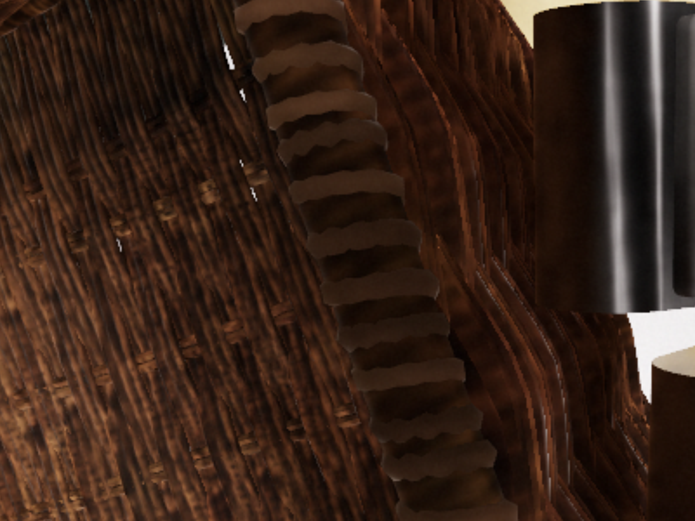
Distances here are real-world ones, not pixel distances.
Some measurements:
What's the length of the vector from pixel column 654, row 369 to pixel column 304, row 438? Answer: Going straight from pixel column 654, row 369 to pixel column 304, row 438 covers 11.2 cm.
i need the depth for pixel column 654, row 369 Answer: The range from the camera to pixel column 654, row 369 is 9.7 cm.
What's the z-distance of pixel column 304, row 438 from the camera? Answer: Pixel column 304, row 438 appears at a camera distance of 19.9 cm.
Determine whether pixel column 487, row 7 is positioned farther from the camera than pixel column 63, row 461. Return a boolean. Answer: false
